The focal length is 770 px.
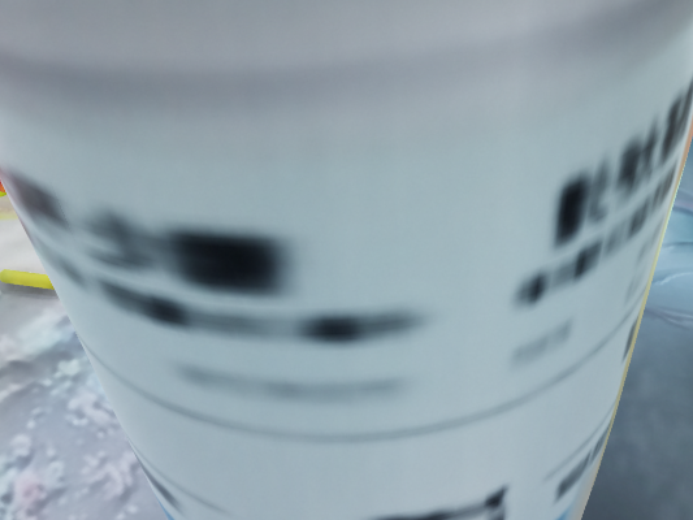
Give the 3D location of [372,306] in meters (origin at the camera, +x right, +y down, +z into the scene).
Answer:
(0.002, 0.004, 0.063)

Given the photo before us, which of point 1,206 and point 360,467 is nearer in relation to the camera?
point 360,467

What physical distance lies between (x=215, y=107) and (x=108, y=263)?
2.2 centimetres

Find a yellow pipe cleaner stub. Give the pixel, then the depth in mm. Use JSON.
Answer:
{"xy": [18, 278], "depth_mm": 293}

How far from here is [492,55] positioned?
0.052m

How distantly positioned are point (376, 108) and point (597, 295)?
33 millimetres

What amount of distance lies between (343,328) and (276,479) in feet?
0.081

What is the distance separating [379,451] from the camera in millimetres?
76

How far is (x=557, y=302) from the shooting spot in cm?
7.0

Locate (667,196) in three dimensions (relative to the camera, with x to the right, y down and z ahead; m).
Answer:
(0.032, -0.006, 0.076)

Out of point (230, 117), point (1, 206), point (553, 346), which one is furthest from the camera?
point (1, 206)

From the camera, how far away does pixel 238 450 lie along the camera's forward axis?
0.079 meters

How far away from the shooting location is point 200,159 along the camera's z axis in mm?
56

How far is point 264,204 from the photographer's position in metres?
0.057

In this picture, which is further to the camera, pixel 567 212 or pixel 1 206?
pixel 1 206

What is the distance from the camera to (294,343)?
0.218 ft

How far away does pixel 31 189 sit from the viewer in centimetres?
6.8
